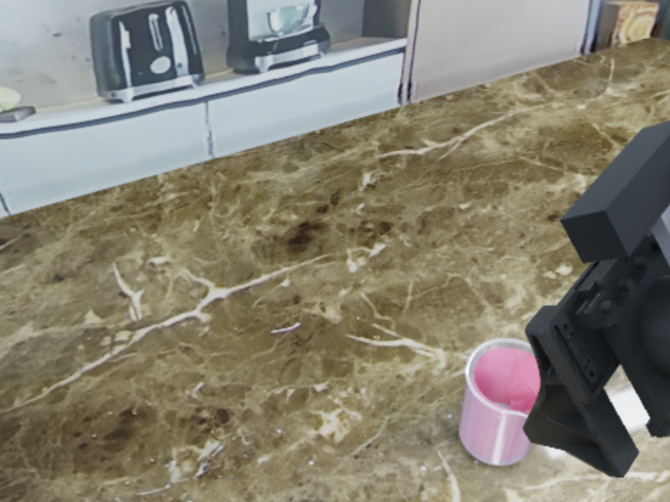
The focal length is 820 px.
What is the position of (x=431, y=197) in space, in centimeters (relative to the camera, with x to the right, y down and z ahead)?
(9.2, -5.1, 78.8)

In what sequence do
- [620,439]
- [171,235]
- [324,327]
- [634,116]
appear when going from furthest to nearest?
[634,116], [171,235], [324,327], [620,439]

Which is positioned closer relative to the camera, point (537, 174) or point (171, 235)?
point (171, 235)

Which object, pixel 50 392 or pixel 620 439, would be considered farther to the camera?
pixel 50 392

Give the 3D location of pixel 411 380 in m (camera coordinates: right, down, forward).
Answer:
(0.060, 0.103, 0.647)

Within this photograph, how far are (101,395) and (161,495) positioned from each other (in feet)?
0.339

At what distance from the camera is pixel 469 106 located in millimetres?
881

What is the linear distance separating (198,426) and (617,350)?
32.9 cm

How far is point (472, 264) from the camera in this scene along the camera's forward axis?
28.69 inches

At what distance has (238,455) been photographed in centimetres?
60.3

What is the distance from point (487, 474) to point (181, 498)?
0.723 ft

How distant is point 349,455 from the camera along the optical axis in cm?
60.3

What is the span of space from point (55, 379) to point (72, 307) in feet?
0.241

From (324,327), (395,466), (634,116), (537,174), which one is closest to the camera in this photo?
(395,466)

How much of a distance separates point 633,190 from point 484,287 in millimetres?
335

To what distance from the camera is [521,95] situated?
893 mm

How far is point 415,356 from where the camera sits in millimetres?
662

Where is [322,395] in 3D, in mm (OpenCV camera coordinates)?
(-10, 113, 638)

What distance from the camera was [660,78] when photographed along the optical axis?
0.911 m

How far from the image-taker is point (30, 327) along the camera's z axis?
0.686 meters

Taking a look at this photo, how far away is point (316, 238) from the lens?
75.2cm

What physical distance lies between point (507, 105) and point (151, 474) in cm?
53.3

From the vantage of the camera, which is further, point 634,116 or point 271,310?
point 634,116
